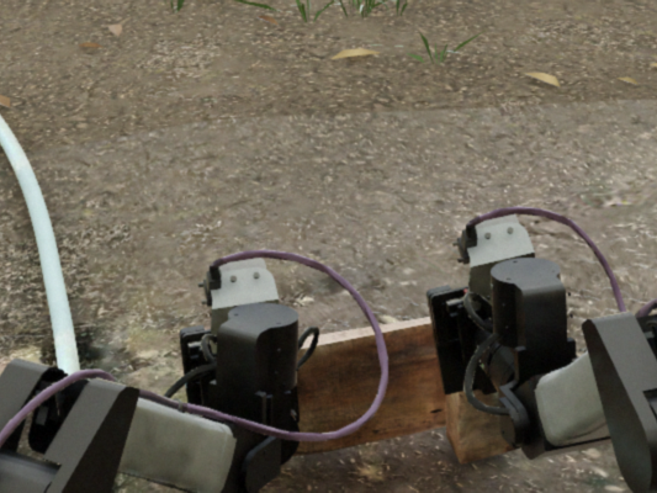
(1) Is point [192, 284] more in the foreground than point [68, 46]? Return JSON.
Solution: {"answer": true}
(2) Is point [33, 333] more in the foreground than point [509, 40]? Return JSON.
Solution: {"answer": true}
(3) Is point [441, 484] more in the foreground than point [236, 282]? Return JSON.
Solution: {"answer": false}
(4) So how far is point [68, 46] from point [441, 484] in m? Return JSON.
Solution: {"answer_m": 1.42}
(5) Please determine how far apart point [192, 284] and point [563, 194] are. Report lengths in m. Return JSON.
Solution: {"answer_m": 0.55}
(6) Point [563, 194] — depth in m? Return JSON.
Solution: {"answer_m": 2.30}
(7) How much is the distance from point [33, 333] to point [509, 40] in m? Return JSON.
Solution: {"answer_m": 1.12}
